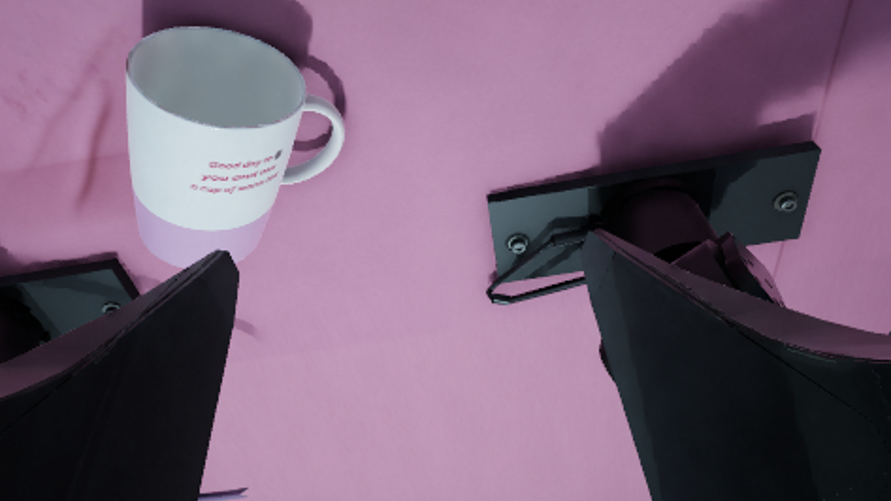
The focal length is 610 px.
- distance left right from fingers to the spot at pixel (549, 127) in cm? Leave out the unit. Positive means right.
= 8.7
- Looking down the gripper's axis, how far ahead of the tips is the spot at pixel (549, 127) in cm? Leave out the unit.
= 17.7
